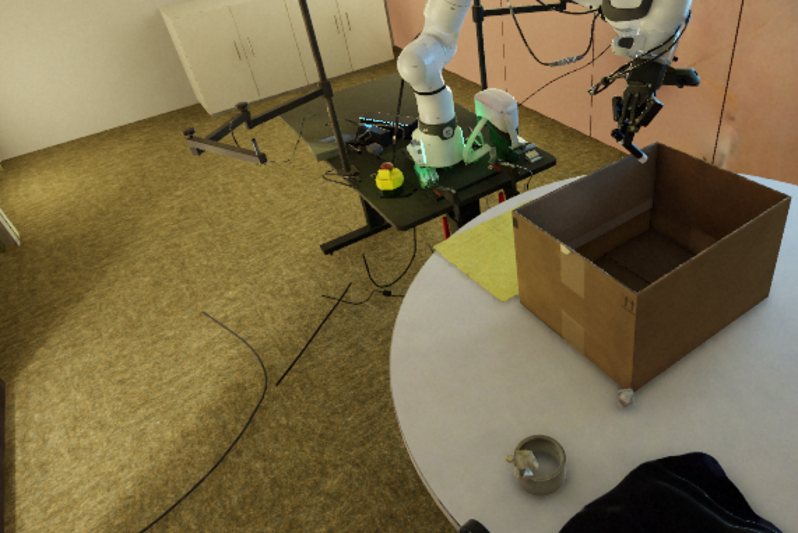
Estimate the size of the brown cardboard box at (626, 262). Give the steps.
Actual span ≈ 54.9 cm
Edge pixels: (543, 322), (746, 177)
Apparent span = √((746 − 543)² + (322 − 177)²) = 249 px
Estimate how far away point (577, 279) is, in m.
1.116
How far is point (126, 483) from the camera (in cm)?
192.3
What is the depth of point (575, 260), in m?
1.096
